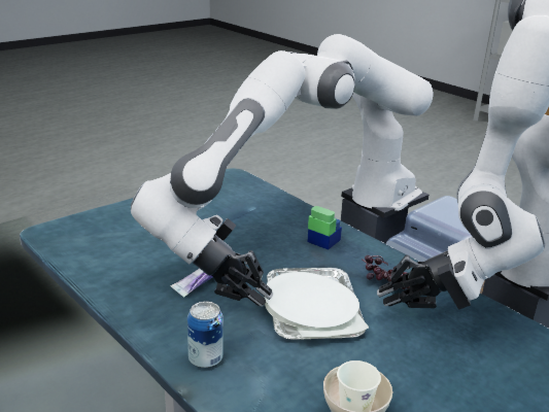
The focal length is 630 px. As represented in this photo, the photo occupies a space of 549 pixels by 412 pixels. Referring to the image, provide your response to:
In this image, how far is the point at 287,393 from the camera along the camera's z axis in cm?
114.6

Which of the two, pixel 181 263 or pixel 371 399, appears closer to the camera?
pixel 371 399

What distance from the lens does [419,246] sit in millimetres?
1726

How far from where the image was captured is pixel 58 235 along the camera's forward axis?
5.338ft

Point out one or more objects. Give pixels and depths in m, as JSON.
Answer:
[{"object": "white cup", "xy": [363, 376], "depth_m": 1.109}, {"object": "blue toy block", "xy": [330, 241], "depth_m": 1.600}, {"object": "white plate", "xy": [306, 304], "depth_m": 1.360}, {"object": "green toy block", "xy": [319, 220], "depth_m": 1.587}, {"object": "dark red grapes", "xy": [383, 274], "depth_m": 1.447}]

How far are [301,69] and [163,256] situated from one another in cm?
56.6

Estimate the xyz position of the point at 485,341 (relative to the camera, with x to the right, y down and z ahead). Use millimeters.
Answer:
(438, 281, 1297)

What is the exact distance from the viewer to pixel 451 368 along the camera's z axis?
1221mm

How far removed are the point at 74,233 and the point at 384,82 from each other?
885 mm

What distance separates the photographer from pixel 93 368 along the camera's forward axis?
234.1 centimetres

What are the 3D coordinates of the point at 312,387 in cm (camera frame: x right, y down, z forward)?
(7.1, 33.6, 116.2)

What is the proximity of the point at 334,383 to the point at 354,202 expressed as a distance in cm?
80.6

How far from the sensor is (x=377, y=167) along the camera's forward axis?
1.761m

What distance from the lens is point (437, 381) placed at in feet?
3.892

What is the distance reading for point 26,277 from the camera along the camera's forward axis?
9.363 feet

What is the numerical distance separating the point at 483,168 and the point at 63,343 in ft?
5.983

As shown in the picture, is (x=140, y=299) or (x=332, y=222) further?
(x=332, y=222)

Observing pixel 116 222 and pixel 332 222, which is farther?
pixel 116 222
